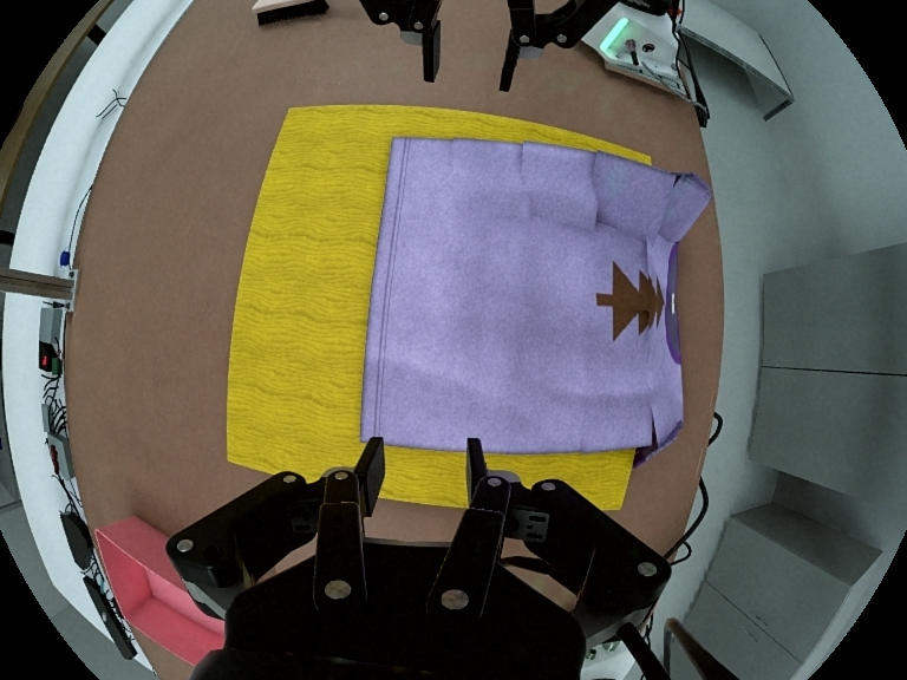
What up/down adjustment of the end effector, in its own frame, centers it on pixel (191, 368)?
down by 0.016m
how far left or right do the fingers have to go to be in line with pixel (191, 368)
left by 0.349m
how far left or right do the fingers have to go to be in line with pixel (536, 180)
right by 0.097m
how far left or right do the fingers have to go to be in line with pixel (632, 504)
right by 0.268m
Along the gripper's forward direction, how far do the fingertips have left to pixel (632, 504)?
0.202m
